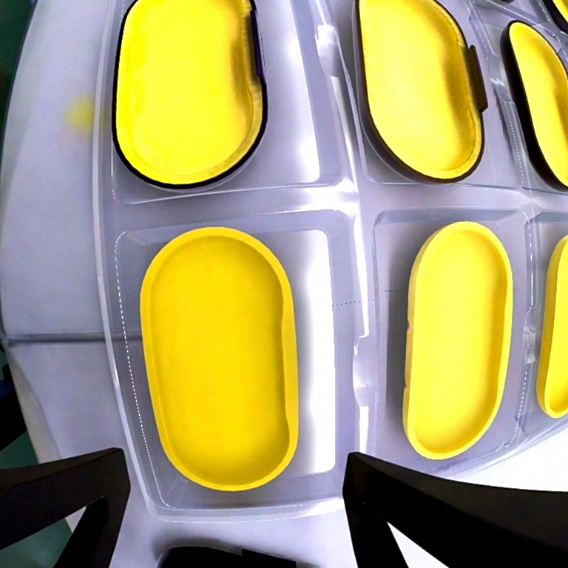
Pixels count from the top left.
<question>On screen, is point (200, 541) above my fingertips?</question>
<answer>No.</answer>
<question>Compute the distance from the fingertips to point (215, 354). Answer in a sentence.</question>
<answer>Point (215, 354) sits 1.5 in from the gripper's fingertips.</answer>
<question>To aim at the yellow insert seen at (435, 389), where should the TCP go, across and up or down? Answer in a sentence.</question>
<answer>For the TCP to aim directly at the yellow insert seen at (435, 389), the required in-plane correction is 2.7 in right and 0.4 in up.</answer>
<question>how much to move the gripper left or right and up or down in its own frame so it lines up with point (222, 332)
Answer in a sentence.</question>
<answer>To line the gripper up with point (222, 332) in its own frame, it should move 0.2 in left and 1.3 in up.</answer>
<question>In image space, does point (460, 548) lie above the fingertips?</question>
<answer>No.</answer>
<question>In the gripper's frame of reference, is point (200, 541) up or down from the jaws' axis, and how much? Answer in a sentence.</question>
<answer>The TCP, moving up or down in the gripper frame to center on point (200, 541), needs to go 2.5 in down.</answer>
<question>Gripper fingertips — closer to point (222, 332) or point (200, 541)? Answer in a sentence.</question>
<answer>Weighing point (222, 332) against point (200, 541), the one closer to the hand is point (222, 332).</answer>
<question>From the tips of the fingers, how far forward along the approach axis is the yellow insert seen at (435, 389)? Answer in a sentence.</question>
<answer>For the fingertips to be even with the yellow insert seen at (435, 389), the arm must advance 1.0 in.</answer>
